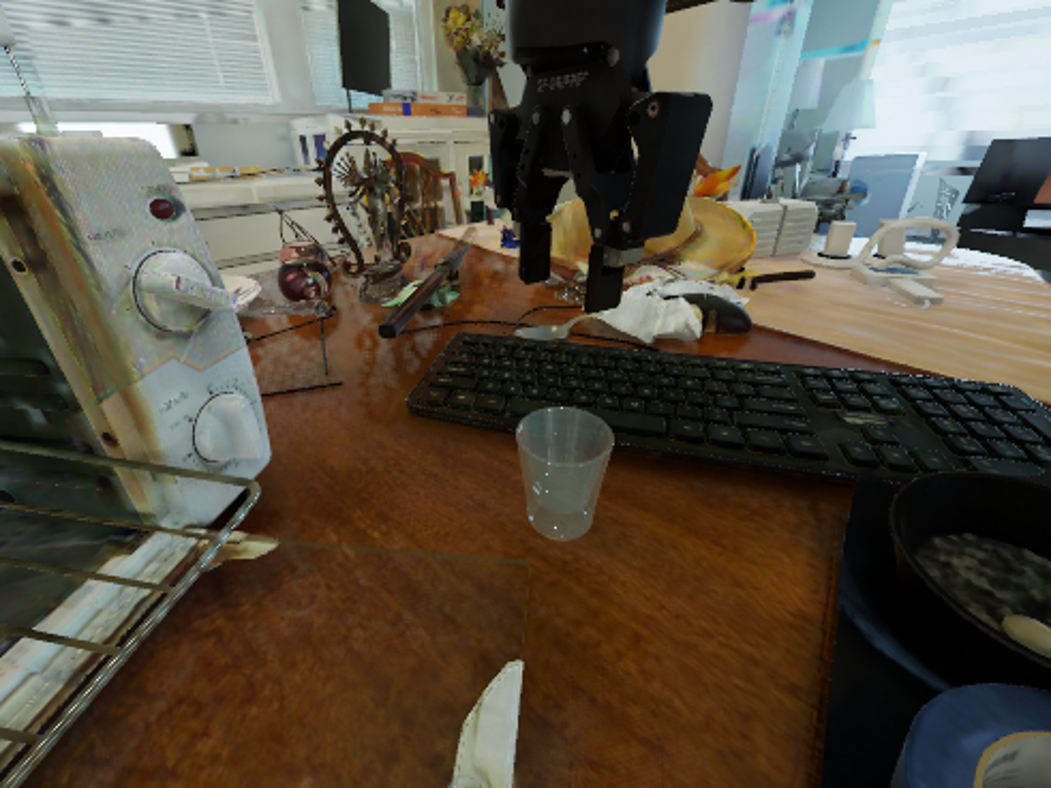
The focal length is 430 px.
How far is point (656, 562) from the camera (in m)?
0.223
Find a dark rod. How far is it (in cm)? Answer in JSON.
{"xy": [409, 305], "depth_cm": 42.9}
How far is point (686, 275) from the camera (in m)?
0.574
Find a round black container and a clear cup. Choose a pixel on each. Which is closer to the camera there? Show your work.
Round black container: pixel (1049, 607), depth ≈ 17.2 cm
Clear cup: pixel (551, 437), depth ≈ 24.9 cm
Depths: 17.2 < 24.9
Answer: round black container
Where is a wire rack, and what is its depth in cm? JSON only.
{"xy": [28, 763], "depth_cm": 10.0}
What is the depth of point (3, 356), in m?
0.177
